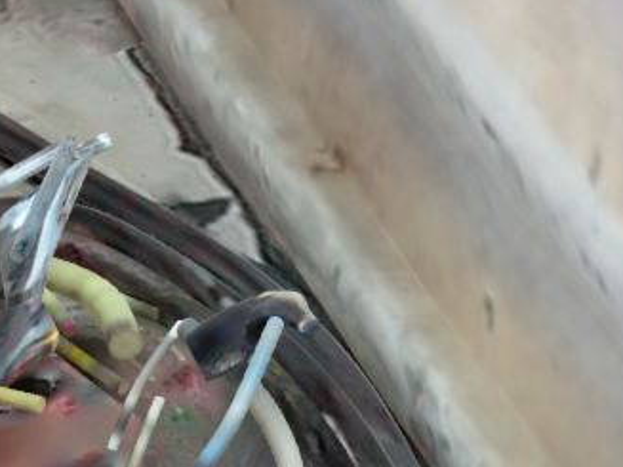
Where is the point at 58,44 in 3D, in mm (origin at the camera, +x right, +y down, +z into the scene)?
(-50, -37, 866)

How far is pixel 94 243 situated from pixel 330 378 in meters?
0.074

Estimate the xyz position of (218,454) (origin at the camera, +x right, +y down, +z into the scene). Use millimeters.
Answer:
(-14, 34, 661)

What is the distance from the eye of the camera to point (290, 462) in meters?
0.691

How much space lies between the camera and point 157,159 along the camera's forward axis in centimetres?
83.6

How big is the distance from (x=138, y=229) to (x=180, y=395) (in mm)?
34

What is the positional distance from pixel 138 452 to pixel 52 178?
4.7 cm

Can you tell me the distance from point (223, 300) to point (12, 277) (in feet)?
0.230

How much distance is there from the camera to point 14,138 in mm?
828

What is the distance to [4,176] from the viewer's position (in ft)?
2.378

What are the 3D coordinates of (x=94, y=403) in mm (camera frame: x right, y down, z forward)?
(-37, 29, 742)

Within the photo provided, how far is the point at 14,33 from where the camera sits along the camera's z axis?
0.868 metres

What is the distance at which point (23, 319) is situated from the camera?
722 millimetres

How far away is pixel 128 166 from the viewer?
834 mm

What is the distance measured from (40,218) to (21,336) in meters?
0.025

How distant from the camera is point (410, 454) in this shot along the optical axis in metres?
0.757

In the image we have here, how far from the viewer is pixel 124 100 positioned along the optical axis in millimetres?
851
